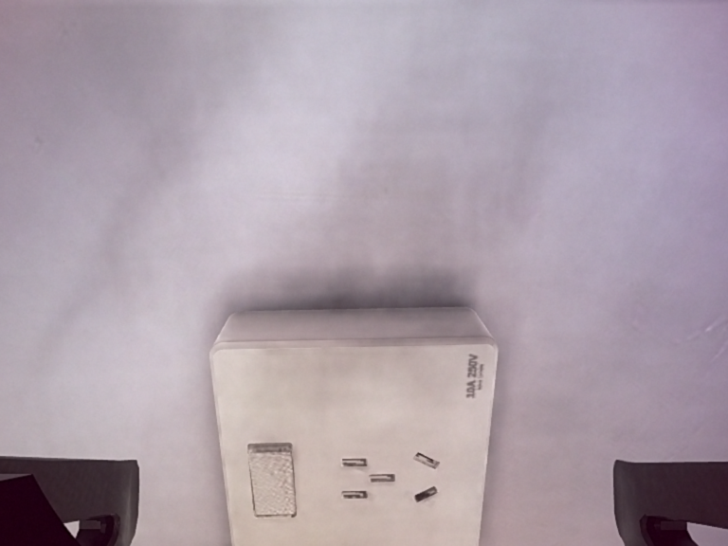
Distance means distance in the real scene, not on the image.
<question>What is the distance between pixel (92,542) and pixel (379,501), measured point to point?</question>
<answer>3.6 inches.</answer>
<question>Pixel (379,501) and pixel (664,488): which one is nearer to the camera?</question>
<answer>Pixel (664,488).</answer>
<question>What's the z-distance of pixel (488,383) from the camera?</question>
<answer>5.1 inches.</answer>
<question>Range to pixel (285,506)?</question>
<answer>5.5 inches.</answer>
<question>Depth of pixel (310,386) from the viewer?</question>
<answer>5.0 inches.</answer>
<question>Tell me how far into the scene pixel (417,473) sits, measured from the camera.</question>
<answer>5.5 inches.</answer>
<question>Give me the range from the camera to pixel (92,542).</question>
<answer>2.9 inches.</answer>
